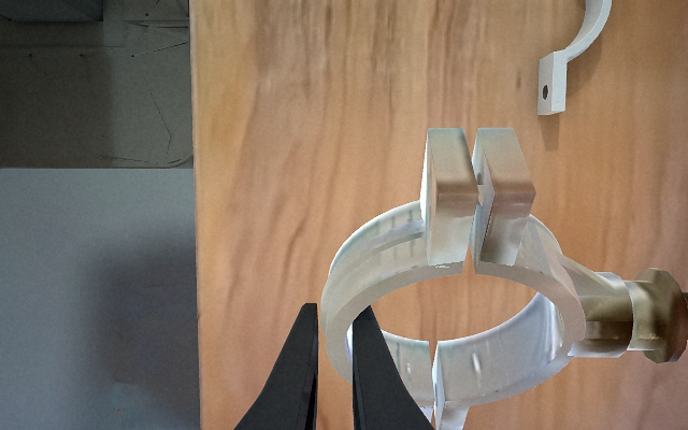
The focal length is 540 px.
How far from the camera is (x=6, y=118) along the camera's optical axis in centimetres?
70.7

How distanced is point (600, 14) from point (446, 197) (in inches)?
6.22

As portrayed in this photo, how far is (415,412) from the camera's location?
88 millimetres

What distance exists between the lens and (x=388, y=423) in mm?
86

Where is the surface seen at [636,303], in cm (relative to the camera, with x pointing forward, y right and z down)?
(12.1, 6.5, 2.0)

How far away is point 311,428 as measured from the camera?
11.8 centimetres

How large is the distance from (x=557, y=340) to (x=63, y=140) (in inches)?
28.69

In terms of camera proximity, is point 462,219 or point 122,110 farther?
point 122,110

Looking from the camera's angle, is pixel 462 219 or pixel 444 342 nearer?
pixel 462 219

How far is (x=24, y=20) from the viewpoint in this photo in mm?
698

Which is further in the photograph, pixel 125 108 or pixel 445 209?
pixel 125 108

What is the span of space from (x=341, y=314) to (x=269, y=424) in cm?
3.0

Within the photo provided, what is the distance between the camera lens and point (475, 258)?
104 mm

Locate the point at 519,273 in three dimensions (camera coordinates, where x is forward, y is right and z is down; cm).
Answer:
(10.3, 3.3, 1.1)

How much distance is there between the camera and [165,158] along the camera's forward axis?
71.0cm

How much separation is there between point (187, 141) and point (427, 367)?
62.1 centimetres

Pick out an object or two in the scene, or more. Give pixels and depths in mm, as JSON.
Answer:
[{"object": "white metal clamp", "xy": [473, 204], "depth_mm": 91}, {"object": "white plastic clamp", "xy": [554, 96], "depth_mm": 207}]

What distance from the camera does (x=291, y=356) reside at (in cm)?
10.7
